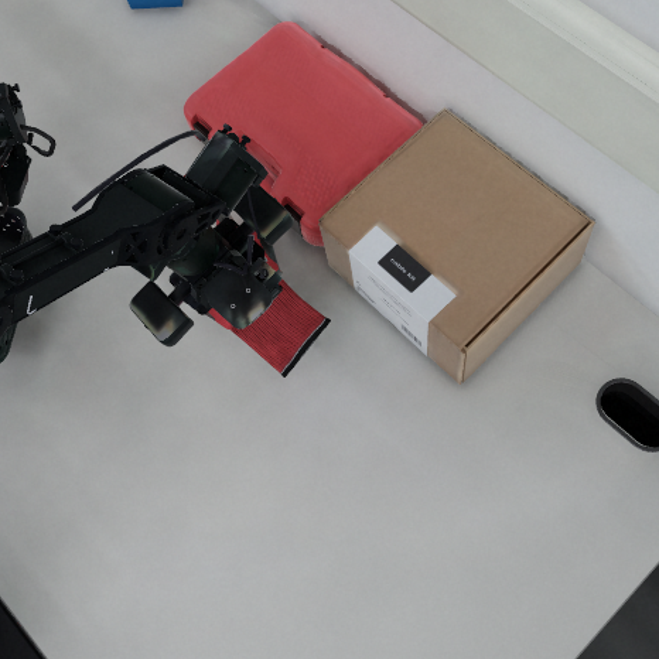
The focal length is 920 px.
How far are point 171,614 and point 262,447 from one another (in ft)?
0.688

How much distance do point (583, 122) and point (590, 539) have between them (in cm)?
47.1

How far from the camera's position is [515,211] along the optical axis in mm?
1070

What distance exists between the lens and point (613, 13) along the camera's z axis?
0.778 meters

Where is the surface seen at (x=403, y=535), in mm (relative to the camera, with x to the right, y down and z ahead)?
(85, 232, 1068)

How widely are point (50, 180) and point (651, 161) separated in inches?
32.30

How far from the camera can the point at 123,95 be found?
1316mm

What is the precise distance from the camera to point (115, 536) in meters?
1.098

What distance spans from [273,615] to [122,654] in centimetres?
17.2

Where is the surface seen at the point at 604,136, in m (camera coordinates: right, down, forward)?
(0.259, -0.183, 0.853)

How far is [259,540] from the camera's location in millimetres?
1081

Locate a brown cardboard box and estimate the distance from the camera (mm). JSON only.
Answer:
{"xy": [464, 246], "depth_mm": 1061}

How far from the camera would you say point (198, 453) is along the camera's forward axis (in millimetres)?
1123

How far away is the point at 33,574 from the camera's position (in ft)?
3.584

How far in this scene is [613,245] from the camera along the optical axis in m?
1.082
